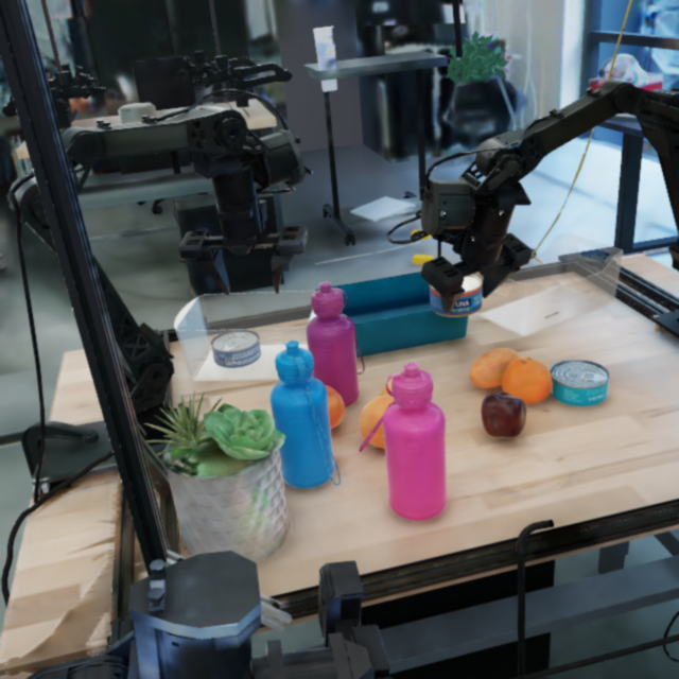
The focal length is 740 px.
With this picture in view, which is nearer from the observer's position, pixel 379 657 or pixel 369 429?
pixel 379 657

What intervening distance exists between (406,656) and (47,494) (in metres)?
0.742

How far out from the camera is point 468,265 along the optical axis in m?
1.127

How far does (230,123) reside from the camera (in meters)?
0.955

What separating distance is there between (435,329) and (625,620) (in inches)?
38.60

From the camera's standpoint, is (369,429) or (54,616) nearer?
(54,616)

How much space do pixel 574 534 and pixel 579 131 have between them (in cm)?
55.1

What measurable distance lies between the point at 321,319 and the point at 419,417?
300 millimetres

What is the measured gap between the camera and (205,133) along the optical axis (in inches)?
37.30

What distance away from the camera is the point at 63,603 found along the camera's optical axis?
821 millimetres

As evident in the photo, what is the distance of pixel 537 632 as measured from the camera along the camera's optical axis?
4.636 ft

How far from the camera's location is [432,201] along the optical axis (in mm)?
1040

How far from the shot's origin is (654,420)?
1.041 meters

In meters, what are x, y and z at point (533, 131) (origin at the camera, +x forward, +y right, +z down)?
(1.033, 0.270, -0.291)

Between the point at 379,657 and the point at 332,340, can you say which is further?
the point at 332,340

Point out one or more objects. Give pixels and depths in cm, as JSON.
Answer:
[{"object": "orange fruit", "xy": [526, 381], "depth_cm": 108.1}, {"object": "green succulent plant", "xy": [229, 475], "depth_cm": 79.2}, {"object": "teal can", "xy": [588, 390], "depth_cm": 107.2}, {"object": "blue water bottle", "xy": [309, 401], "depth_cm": 90.7}, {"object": "clear bin", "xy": [537, 291], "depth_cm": 126.0}]

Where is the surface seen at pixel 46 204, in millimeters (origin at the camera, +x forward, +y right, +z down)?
(548, -217, -100)

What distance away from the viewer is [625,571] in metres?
1.505
